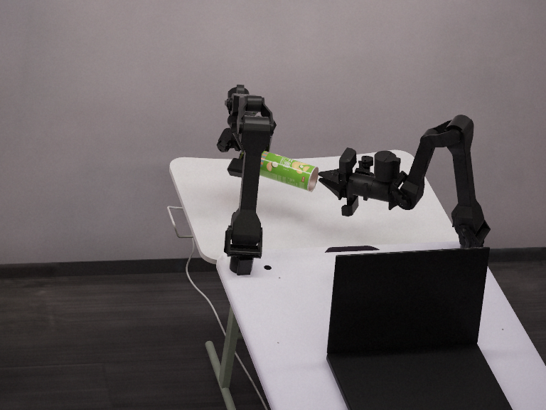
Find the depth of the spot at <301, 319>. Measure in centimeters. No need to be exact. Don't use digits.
Four hundred ten centimetres

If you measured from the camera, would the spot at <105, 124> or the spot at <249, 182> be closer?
The spot at <249, 182>

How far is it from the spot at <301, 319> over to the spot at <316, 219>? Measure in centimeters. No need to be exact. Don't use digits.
Fifty-five centimetres

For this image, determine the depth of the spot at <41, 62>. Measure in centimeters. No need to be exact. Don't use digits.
Four hundred eighty-four centimetres

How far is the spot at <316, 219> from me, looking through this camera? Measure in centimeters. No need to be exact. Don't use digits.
Four hundred fifty-nine centimetres

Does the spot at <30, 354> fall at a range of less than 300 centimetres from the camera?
No

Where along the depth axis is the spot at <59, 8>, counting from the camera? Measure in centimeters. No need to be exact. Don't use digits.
Four hundred seventy-five centimetres

